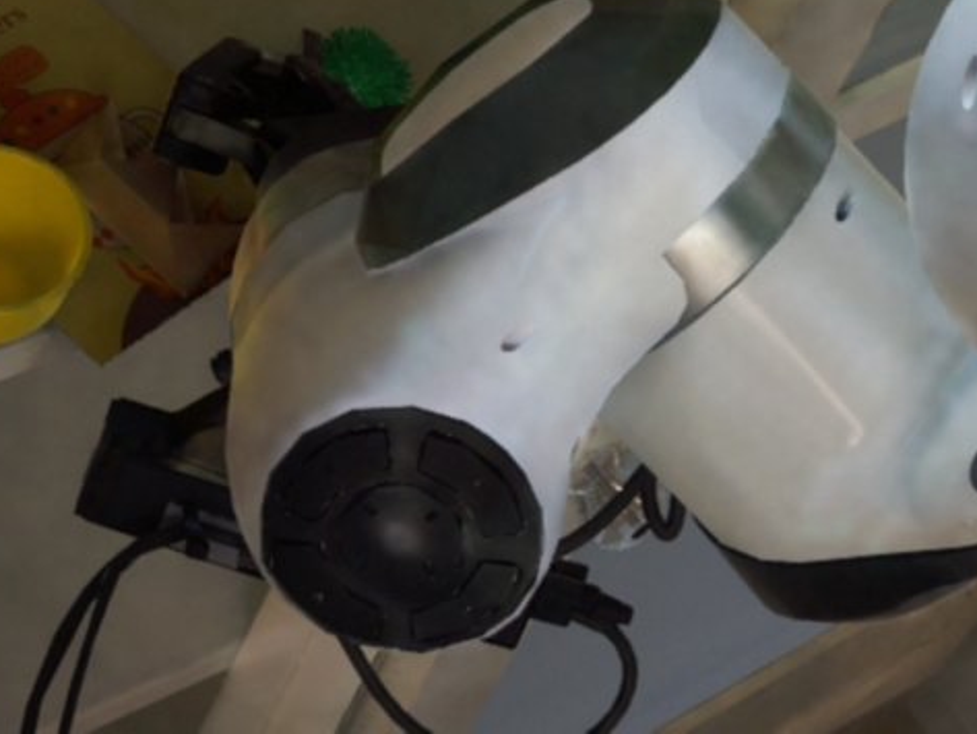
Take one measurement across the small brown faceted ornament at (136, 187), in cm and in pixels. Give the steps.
Physical span ≈ 6.0 cm
Opposite edges: (80, 133), (214, 263)
Apparent span = √((214 - 80)² + (263 - 133)²) = 187 px
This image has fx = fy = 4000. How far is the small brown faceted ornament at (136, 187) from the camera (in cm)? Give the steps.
Depth = focal length · physical span / apparent span = 4000 · 6.0 / 187 = 128.3 cm
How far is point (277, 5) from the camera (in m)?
1.341
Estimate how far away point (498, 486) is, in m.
0.956
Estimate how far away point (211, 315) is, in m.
1.610
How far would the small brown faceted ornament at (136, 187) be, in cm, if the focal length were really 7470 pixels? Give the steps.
Depth = focal length · physical span / apparent span = 7470 · 6.0 / 187 = 239.7 cm
